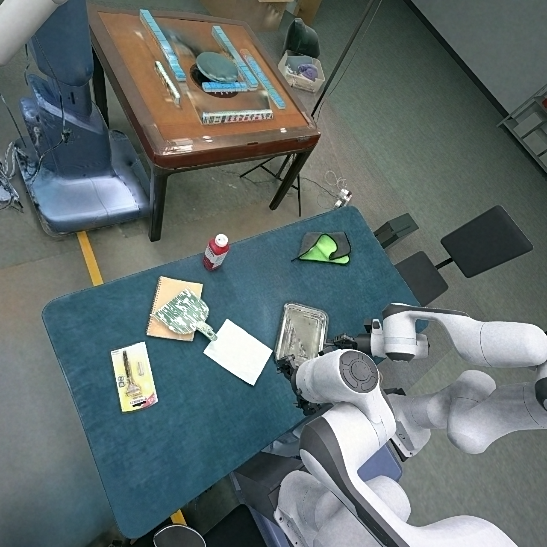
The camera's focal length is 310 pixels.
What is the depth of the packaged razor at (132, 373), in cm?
92.1
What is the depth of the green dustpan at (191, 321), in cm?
107.0
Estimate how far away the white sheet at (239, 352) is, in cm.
109.2
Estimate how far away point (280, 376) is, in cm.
111.1
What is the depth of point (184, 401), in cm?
96.5
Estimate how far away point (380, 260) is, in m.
1.545
